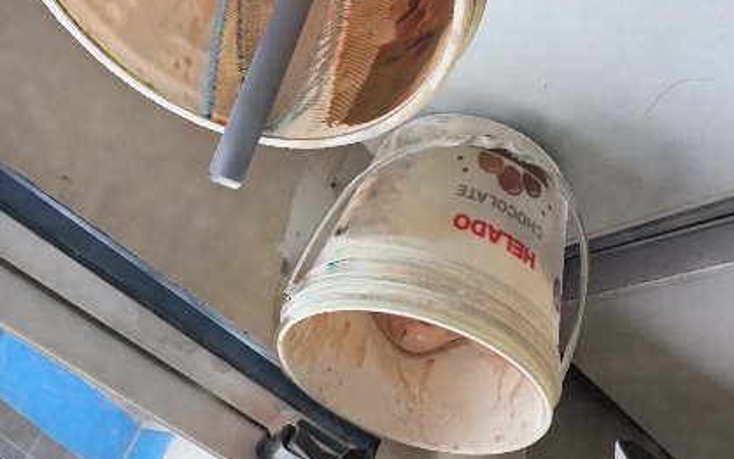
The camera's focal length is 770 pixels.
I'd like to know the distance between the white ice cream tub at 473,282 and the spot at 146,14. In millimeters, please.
around 239 millimeters
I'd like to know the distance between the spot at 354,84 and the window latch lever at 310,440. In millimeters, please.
around 295 millimeters
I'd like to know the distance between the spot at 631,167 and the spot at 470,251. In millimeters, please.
around 167 millimeters
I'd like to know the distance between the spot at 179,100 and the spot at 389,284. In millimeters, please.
around 170 millimeters
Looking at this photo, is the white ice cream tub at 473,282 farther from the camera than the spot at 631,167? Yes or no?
no
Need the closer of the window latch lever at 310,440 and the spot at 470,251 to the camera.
the spot at 470,251
